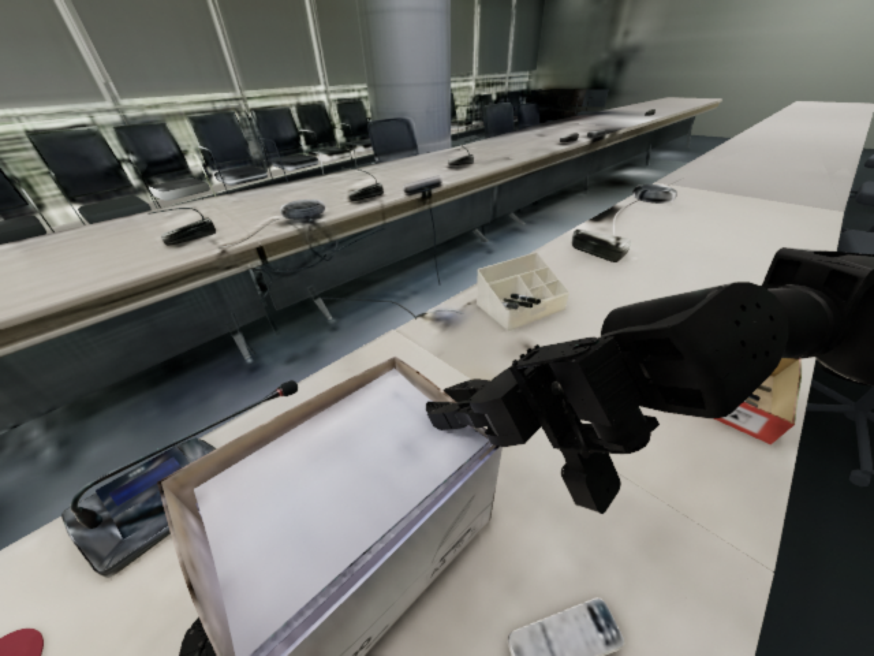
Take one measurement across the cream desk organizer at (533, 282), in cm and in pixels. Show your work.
True size ≈ 25.5 cm
Edges: (477, 305), (556, 276)
Size in the image = √((556 − 477)² + (305 − 276)²) = 84 px
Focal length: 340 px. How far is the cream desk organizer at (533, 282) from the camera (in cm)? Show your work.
Distance = focal length × true size / size in the image = 340 × 25.5 / 84 = 103.2 cm
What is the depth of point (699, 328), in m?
0.24
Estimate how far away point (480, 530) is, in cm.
54.4
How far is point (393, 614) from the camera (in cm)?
43.6
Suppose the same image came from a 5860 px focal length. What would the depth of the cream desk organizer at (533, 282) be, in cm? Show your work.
Distance = focal length × true size / size in the image = 5860 × 25.5 / 84 = 1778.9 cm
